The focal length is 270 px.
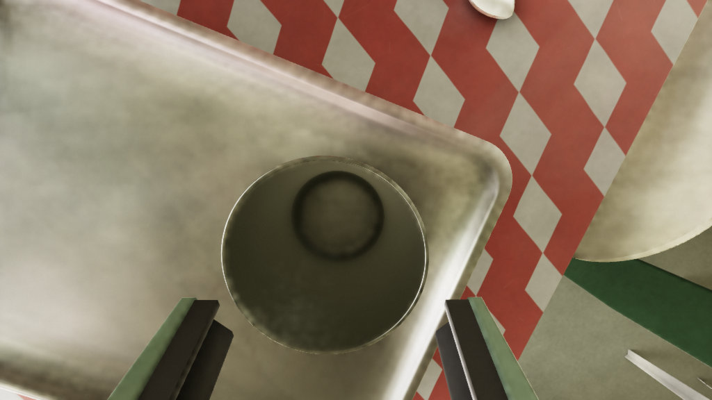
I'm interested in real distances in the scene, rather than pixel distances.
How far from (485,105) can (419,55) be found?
0.251ft

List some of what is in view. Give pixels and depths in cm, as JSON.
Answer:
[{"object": "off-white angled bar", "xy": [674, 382], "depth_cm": 94.6}, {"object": "steel cup", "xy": [316, 265], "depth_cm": 14.8}]

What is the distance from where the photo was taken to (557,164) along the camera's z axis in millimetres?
261

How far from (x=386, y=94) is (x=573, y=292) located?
1257mm

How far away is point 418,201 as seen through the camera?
0.16m

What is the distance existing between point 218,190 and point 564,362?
4.940ft

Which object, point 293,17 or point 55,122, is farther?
point 293,17

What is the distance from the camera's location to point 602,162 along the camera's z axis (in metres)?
0.26

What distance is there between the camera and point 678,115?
1.069 ft

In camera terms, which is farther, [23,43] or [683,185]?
[683,185]

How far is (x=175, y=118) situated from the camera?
154 millimetres

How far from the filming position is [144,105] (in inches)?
6.01

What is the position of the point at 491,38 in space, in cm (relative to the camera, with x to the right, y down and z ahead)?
(12.1, -14.5, 24.4)

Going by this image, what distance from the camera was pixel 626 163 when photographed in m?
0.36

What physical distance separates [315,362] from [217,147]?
0.15 metres

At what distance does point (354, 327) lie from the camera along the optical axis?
0.336 feet

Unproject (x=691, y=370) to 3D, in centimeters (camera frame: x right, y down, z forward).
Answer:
(139.4, 70.9, 112.9)

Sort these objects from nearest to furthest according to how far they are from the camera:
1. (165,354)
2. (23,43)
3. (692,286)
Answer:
1. (165,354)
2. (23,43)
3. (692,286)
